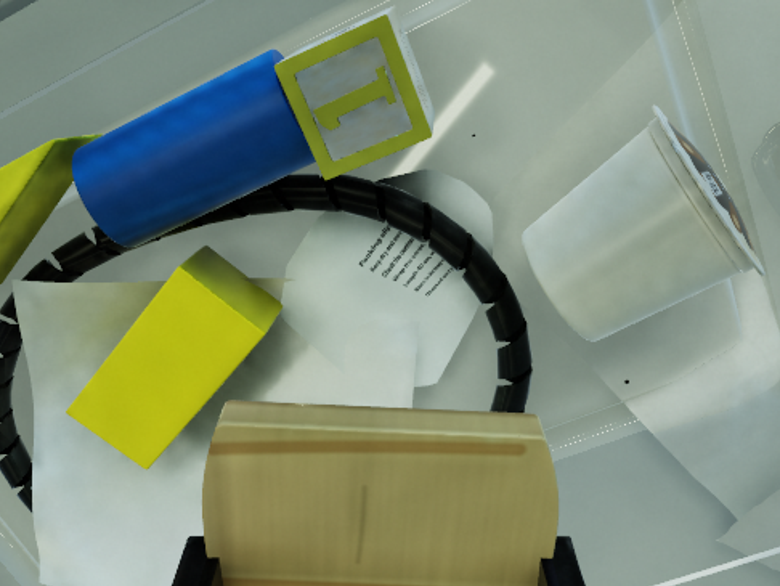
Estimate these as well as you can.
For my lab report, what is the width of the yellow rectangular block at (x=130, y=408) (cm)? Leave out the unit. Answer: 3.0
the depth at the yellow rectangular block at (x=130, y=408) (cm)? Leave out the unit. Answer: 22.9
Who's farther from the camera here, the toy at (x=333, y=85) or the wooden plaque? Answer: toy
